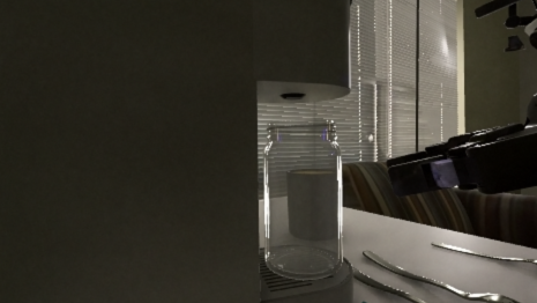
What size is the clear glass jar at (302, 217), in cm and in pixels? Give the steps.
True span ≈ 13.4 cm
Opposite edges: (301, 120), (303, 279)
Apparent span = sqrt((303 - 301)^2 + (279 - 120)^2) = 159 px
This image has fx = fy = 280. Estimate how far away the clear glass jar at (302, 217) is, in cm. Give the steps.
Depth = focal length * true span / apparent span = 280 * 13.4 / 159 = 23.6 cm
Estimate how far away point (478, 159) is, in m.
0.154
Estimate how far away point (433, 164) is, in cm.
17.7
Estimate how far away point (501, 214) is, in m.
1.026
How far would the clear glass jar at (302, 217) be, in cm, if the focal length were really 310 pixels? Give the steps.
Depth = focal length * true span / apparent span = 310 * 13.4 / 159 = 26.1 cm
